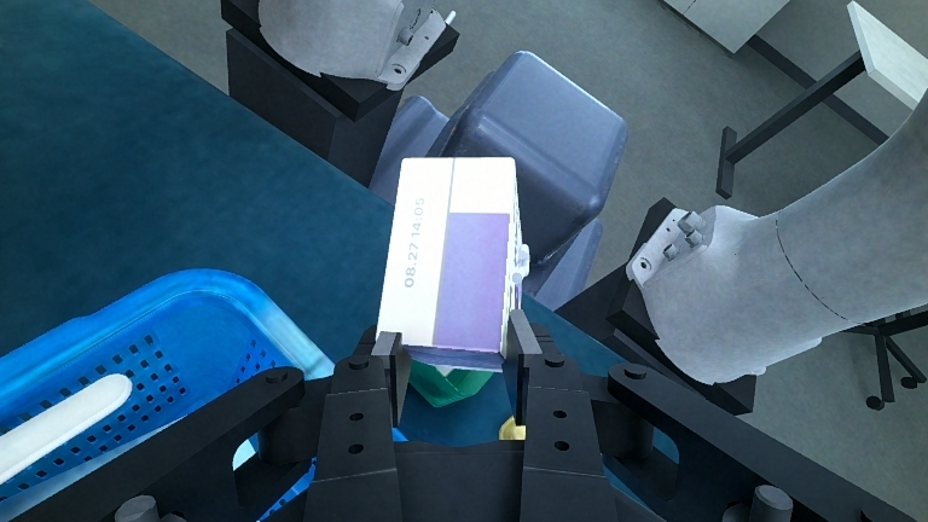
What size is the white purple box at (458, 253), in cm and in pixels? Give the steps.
Real size ~ 7.6 cm
Endpoints: (442, 367), (473, 158)
Size in pixels = sqrt((473 - 442)**2 + (367 - 158)**2) = 211 px
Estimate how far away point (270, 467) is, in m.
0.102
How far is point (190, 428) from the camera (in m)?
0.085
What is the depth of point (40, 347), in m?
0.188
